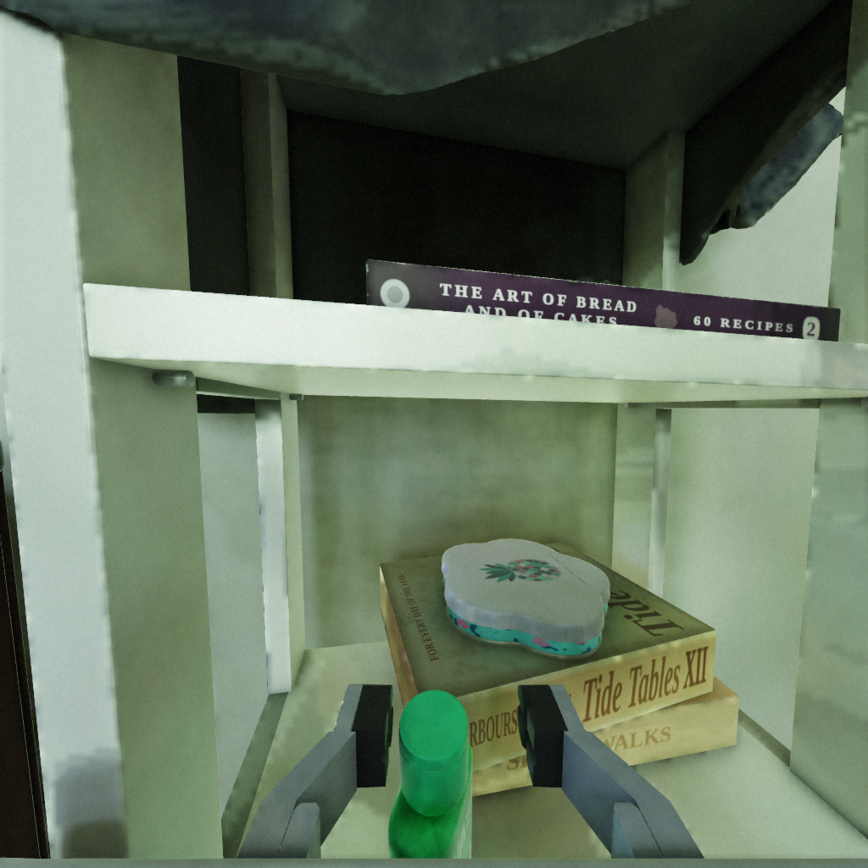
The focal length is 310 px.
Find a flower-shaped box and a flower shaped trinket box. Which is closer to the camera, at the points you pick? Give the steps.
Flower-shaped box: at (475, 583), depth ≈ 20.1 cm
Flower shaped trinket box: at (526, 643), depth ≈ 17.1 cm
Compare the depths: 17.1 < 20.1
Closer to the camera: flower shaped trinket box
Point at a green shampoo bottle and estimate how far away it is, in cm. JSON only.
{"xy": [437, 819], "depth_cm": 9.4}
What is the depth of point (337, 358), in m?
0.081
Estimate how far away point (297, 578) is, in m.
0.245
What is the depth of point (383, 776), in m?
0.090
